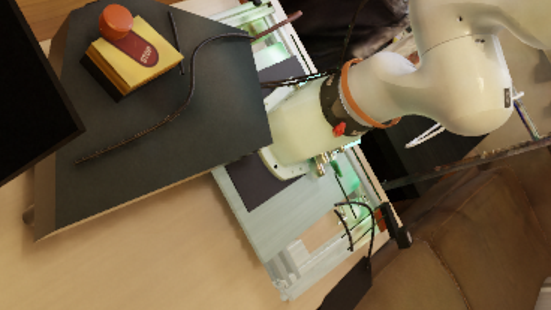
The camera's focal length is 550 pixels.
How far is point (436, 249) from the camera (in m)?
1.656
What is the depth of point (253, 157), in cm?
95.8
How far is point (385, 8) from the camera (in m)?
1.496
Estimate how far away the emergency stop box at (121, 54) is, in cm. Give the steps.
True span ≈ 10.0 cm
Endpoints: (96, 80), (150, 27)
Span in the image = √((150 − 96)² + (80 − 27)²) = 76 px
Depth = focal length × true span ÷ span in the image = 550 × 10.0 ÷ 76 = 72.4 cm
